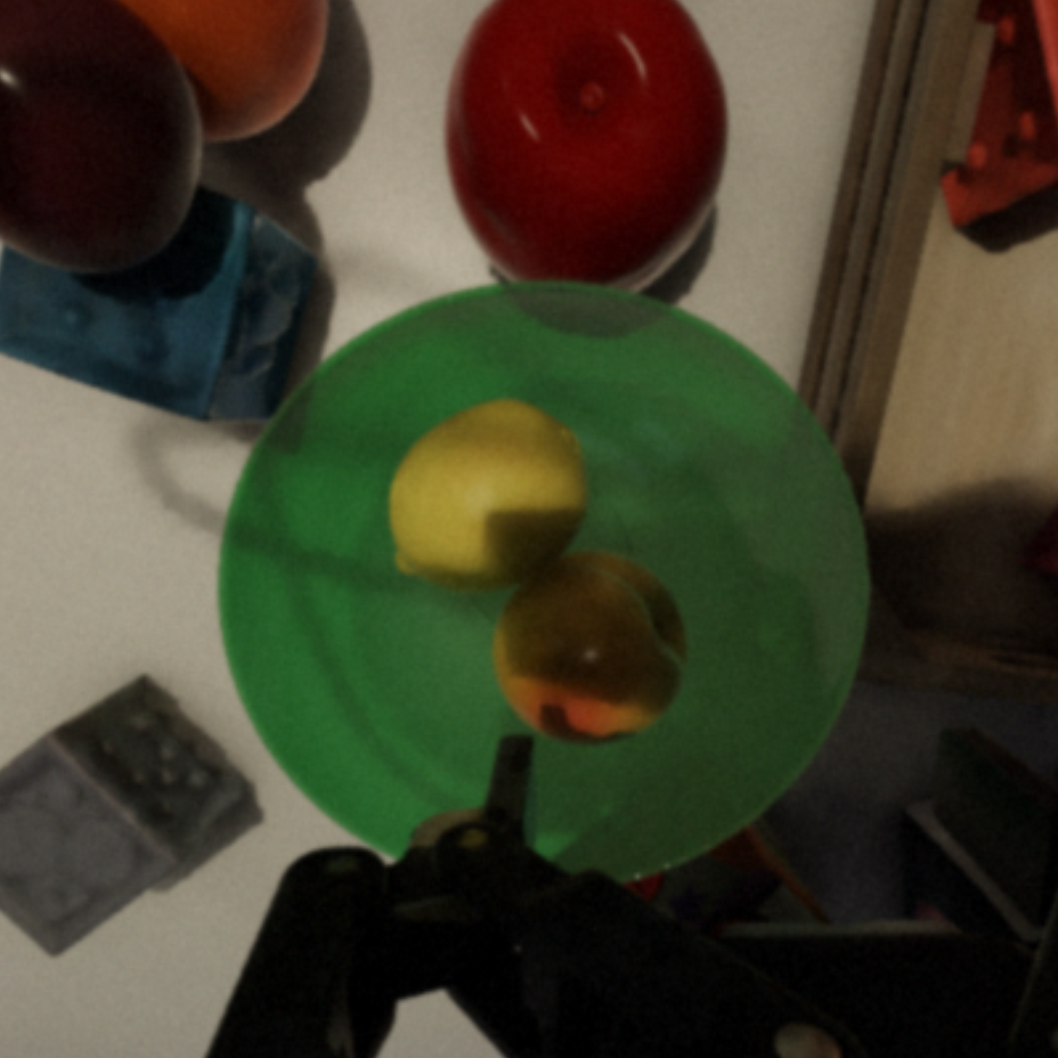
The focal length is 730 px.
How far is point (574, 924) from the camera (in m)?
0.08
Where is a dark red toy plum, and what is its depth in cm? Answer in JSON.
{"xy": [43, 54], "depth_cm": 13.2}
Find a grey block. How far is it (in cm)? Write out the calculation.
Pixel: (123, 759)
Endpoints: (32, 744), (148, 889)
Size in pixels = √((148 − 32)² + (889 − 744)²) = 186 px
Real size ≈ 5.4 cm
Depth = focal length × real size ÷ size in pixels = 730 × 5.4 ÷ 186 = 21.2 cm
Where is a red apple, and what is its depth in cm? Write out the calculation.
Pixel: (531, 117)
Endpoints: (446, 108), (728, 133)
Size in pixels = √((728 − 446)² + (133 − 108)²) = 283 px
Real size ≈ 6.7 cm
Depth = focal length × real size ÷ size in pixels = 730 × 6.7 ÷ 283 = 17.3 cm
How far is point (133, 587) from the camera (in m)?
0.25
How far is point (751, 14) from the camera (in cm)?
21.8
